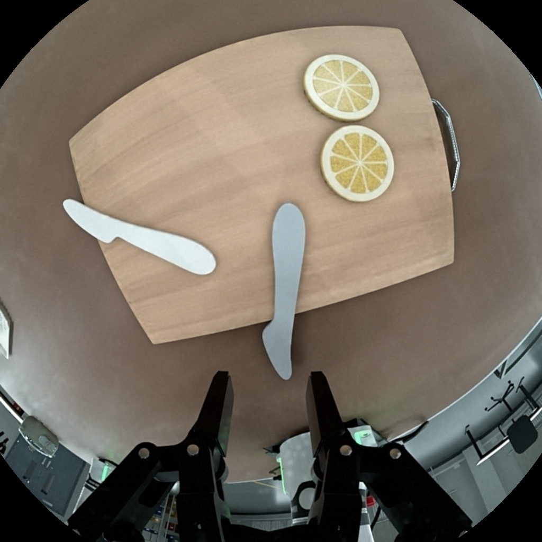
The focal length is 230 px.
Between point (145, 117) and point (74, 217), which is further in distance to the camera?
point (74, 217)

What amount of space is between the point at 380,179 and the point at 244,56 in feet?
0.467

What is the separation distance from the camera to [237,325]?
0.202 meters

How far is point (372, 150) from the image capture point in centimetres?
13.8

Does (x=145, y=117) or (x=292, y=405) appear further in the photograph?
(x=292, y=405)

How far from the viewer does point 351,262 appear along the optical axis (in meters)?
0.178

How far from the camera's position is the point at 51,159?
146 mm

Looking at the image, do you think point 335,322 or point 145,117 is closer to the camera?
point 145,117

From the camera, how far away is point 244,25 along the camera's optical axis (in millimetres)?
110

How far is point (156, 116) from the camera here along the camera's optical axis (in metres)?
0.132

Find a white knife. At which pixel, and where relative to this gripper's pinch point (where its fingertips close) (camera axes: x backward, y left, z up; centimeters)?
[154, 242], offset (-6.2, 9.6, 8.3)

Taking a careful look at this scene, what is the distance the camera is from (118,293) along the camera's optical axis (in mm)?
209

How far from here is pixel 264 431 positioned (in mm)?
307

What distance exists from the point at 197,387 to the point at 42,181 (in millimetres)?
338

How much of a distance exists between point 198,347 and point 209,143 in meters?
0.205

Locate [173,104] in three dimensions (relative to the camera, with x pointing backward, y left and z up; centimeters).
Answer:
(-12.9, 7.5, 12.9)

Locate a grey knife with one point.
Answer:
(288, 281)

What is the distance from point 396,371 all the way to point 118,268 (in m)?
0.352

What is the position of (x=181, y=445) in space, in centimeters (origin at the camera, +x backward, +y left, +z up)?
(-6.1, 3.3, -6.5)
